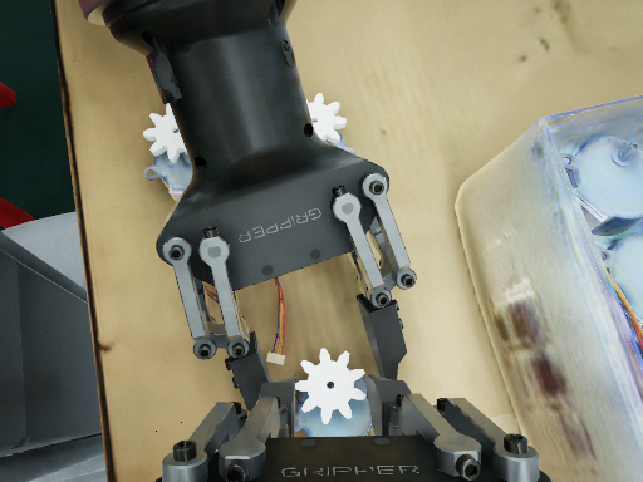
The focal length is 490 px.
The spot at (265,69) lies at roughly 16cm from the camera.
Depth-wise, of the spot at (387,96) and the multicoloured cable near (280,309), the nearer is the multicoloured cable near (280,309).
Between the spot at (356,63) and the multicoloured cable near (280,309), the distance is 16cm.
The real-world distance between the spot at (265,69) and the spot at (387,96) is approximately 15cm.
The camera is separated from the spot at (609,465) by 19cm.
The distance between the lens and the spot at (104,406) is 25cm.
